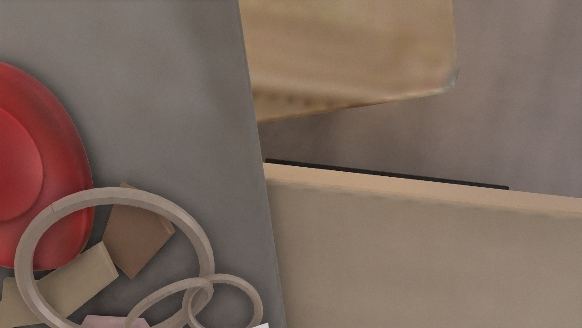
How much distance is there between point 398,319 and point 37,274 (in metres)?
0.079

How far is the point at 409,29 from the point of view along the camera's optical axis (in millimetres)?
429

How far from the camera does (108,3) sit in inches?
3.95

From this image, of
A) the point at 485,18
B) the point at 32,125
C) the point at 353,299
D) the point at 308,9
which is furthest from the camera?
the point at 485,18

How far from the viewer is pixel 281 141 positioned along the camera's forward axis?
0.879 meters

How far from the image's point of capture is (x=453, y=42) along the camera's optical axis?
17.03 inches

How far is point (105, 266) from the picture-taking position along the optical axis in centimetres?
9.9

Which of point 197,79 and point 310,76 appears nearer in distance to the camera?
point 197,79

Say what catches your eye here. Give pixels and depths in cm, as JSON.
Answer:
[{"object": "keychain", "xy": [63, 205], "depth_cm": 8.9}]

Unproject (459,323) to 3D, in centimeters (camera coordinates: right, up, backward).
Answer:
(4.0, -3.8, -13.8)

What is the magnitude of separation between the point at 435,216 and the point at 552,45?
856mm

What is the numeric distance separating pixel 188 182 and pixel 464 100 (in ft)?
2.750

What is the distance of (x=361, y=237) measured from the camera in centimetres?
13.3

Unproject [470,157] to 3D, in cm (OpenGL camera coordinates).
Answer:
(27.7, 0.9, -90.4)

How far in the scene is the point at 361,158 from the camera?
2.926 ft

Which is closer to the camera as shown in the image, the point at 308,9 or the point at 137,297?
the point at 137,297

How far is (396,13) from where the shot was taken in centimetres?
42.6

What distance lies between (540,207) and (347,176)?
4.6 centimetres
